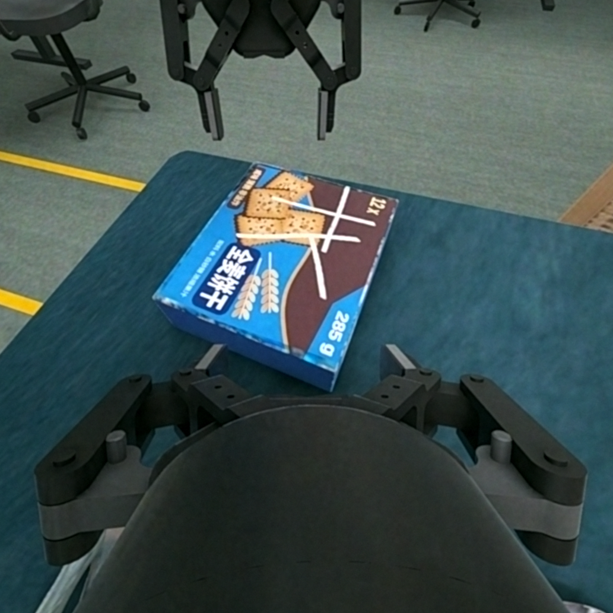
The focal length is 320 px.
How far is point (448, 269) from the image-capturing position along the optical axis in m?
0.301

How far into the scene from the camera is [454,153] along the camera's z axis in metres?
1.516

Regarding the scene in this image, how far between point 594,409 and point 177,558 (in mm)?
306

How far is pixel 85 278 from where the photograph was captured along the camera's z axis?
0.295 meters

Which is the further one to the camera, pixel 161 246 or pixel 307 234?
pixel 161 246

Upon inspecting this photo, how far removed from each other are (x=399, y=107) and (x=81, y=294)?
6.403 ft

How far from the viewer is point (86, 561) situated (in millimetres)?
176

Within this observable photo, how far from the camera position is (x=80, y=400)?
0.241m

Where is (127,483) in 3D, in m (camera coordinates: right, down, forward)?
(-0.047, 0.045, 0.085)

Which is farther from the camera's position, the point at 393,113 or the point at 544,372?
the point at 393,113

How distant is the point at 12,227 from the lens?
1283 mm

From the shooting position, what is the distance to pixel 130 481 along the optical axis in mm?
85

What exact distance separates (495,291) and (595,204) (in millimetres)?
311

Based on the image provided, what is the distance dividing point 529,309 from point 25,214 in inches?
70.67

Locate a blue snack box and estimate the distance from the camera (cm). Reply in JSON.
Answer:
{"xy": [303, 263], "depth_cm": 24.2}

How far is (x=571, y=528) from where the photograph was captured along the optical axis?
0.268 ft

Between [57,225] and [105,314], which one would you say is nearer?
[105,314]

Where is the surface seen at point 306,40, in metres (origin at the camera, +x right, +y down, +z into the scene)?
(0.000, -0.192, 0.216)
